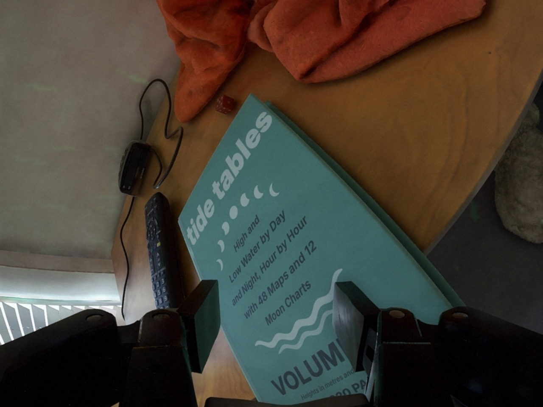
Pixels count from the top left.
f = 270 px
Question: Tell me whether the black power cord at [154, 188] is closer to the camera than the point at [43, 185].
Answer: Yes.

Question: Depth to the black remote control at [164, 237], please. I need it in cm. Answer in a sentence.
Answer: The black remote control at [164, 237] sits 32.0 cm from the camera.

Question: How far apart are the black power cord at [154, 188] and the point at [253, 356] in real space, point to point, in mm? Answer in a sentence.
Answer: The Euclidean distance from the black power cord at [154, 188] to the point at [253, 356] measures 253 mm.

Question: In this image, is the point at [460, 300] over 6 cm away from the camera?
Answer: Yes.

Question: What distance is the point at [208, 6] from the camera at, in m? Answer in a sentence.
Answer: Measured from the camera, the point at [208, 6] is 0.229 m away.

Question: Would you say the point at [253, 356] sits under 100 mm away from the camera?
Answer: No.

